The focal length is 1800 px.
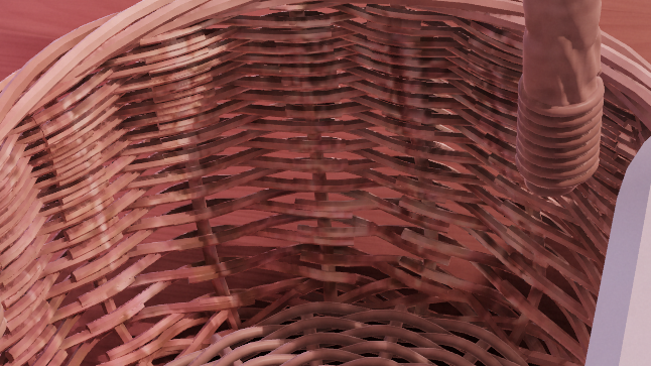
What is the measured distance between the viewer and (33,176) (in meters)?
0.49

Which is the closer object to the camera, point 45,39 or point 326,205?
point 326,205

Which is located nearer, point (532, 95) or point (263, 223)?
point (532, 95)

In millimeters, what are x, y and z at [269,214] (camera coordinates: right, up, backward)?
(-18, -10, -588)

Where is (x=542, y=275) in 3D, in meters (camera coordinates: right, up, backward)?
(0.064, -0.027, -0.533)

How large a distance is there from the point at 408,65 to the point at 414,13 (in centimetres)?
2.2

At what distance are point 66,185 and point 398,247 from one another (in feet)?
0.39

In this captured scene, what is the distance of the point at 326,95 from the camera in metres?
0.52

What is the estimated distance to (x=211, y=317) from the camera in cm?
55.0

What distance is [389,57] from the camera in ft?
1.65

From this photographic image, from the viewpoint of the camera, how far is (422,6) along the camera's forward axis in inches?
18.89

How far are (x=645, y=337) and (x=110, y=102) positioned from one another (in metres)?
0.35

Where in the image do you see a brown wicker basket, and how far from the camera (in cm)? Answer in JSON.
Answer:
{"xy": [576, 115], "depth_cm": 40.4}

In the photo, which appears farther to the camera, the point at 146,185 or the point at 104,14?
the point at 104,14

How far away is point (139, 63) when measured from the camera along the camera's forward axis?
1.597 ft

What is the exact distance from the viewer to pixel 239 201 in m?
0.55

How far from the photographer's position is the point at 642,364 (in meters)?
0.15

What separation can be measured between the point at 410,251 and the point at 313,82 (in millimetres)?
67
